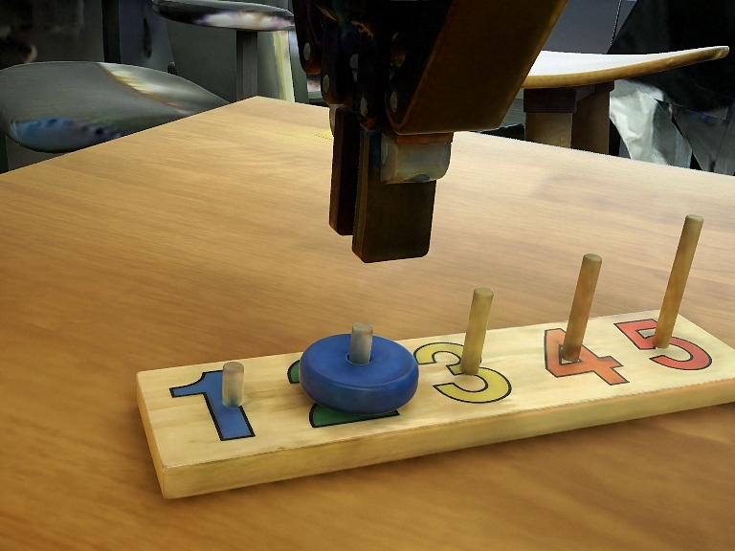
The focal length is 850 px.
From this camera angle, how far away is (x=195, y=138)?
1.938 ft

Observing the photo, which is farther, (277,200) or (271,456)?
(277,200)

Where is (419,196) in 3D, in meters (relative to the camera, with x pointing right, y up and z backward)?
(0.015, 0.022, -0.236)

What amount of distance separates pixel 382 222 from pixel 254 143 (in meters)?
0.374

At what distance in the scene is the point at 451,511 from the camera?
0.784ft

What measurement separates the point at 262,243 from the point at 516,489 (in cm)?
20.7

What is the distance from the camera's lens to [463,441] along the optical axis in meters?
0.265

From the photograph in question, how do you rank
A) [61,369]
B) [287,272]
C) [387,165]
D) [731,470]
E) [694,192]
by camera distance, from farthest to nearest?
[694,192] > [287,272] > [61,369] > [731,470] > [387,165]

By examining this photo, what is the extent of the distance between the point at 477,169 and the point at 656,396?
305 mm

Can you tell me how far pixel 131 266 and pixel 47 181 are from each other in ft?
0.443

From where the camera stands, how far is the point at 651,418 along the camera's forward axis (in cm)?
29.4

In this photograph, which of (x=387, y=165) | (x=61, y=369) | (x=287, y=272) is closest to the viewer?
(x=387, y=165)

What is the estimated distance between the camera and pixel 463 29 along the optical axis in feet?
0.574

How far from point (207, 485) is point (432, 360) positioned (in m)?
0.094

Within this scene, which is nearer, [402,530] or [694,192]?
[402,530]

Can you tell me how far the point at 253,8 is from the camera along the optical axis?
1.327m

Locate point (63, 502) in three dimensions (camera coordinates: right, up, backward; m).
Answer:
(-0.082, -0.062, -0.230)

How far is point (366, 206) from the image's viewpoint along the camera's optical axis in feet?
0.757

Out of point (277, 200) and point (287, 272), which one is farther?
point (277, 200)

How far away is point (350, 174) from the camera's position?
248mm

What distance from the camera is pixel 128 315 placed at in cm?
33.5

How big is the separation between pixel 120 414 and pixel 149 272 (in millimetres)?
115

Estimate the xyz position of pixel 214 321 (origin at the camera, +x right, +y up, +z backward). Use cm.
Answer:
(-6.0, -1.8, -33.5)
